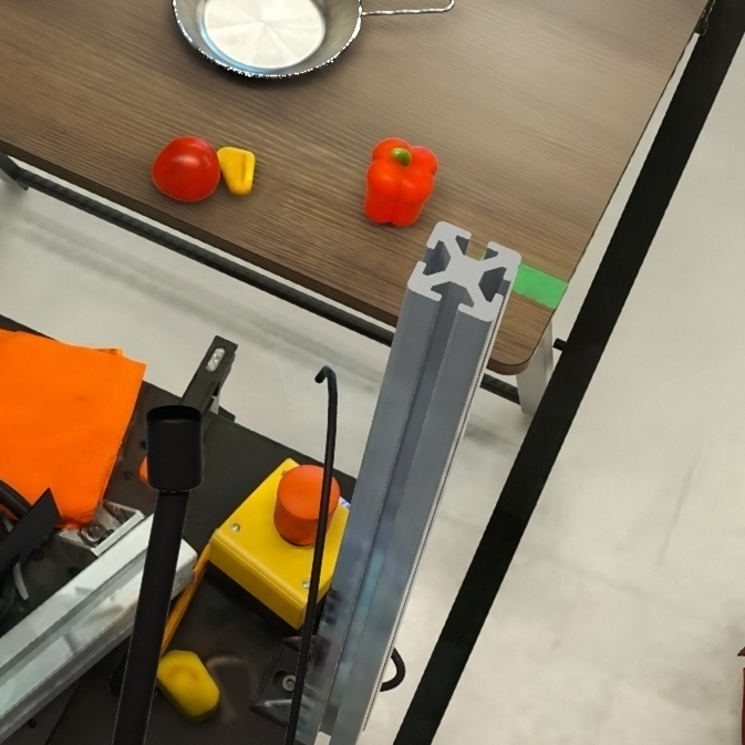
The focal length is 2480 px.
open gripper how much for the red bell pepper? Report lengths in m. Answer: 0.05 m wide.
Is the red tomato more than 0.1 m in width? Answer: no
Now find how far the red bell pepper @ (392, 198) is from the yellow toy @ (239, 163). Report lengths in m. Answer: I'd say 0.12 m.
